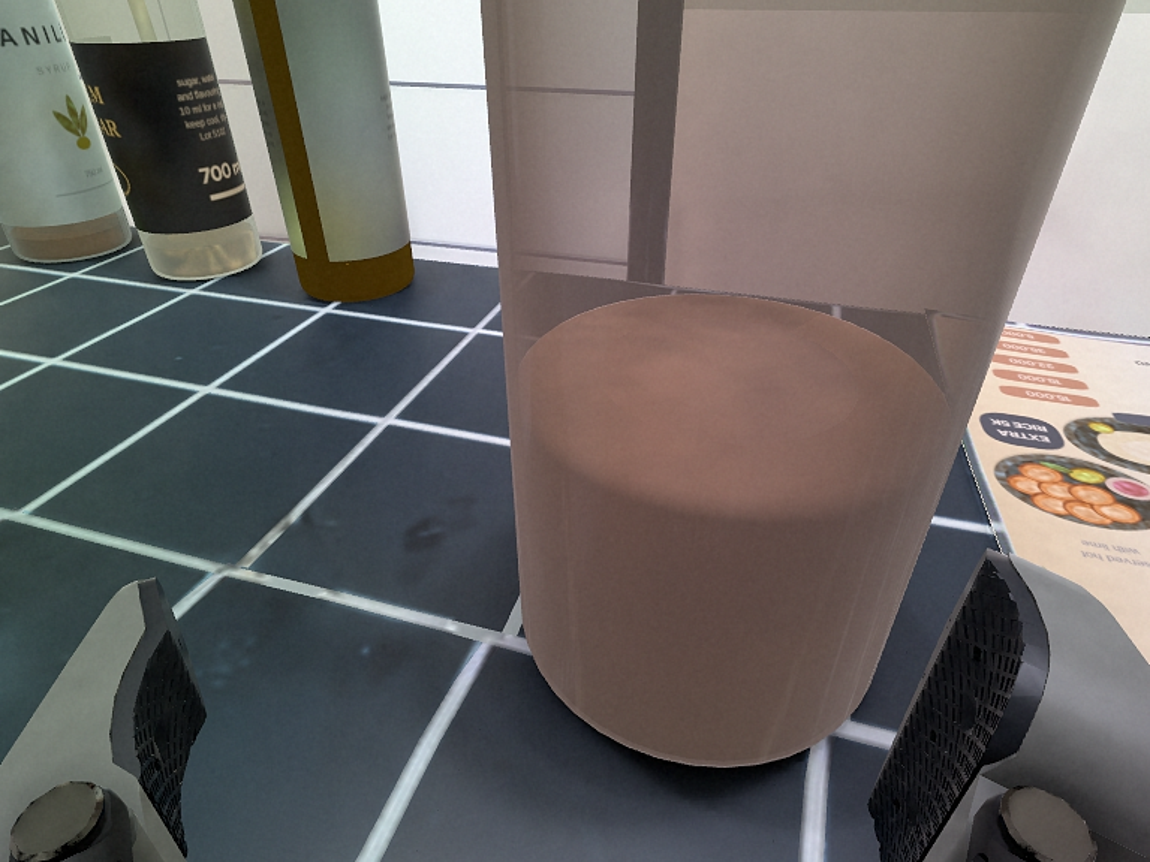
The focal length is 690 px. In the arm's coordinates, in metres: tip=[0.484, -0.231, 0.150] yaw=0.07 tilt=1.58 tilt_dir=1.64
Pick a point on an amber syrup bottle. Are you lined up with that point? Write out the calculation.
Amber syrup bottle: pixel (327, 109)
Spot straight below the gripper: (565, 787)
Error right in the picture ~ -0.135 m
Error up in the picture ~ 0.300 m
Picture right, in the arm's axes = (cos(yaw), sin(yaw)) = (cos(0.07), sin(0.07)) = (0.998, 0.070)
Picture up, in the arm's axes = (-sin(yaw), cos(yaw)) = (-0.070, 0.998)
Move = error right * picture right + error up * picture up = -0.135 * (0.998, 0.070) + 0.300 * (-0.070, 0.998) = (-0.156, 0.290) m
Goal = tip + move = (0.484, -0.231) + (-0.156, 0.290) = (0.328, 0.059) m
Distance to move = sqrt((-0.156)**2 + 0.290**2) = 0.329 m
Lined up (within 0.02 m)? 0.329 >= 0.02, so no
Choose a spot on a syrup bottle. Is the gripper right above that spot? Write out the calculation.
Syrup bottle: pixel (160, 174)
Spot straight below the gripper: (565, 787)
Error right in the picture ~ -0.255 m
Error up in the picture ~ 0.334 m
Picture right, in the arm's axes = (cos(yaw), sin(yaw)) = (cos(0.07), sin(0.07)) = (0.998, 0.070)
Picture up, in the arm's axes = (-sin(yaw), cos(yaw)) = (-0.070, 0.998)
Move = error right * picture right + error up * picture up = -0.255 * (0.998, 0.070) + 0.334 * (-0.070, 0.998) = (-0.278, 0.315) m
Goal = tip + move = (0.484, -0.231) + (-0.278, 0.315) = (0.206, 0.084) m
Distance to move = sqrt((-0.278)**2 + 0.315**2) = 0.420 m
Lined up (within 0.02 m)? 0.420 >= 0.02, so no
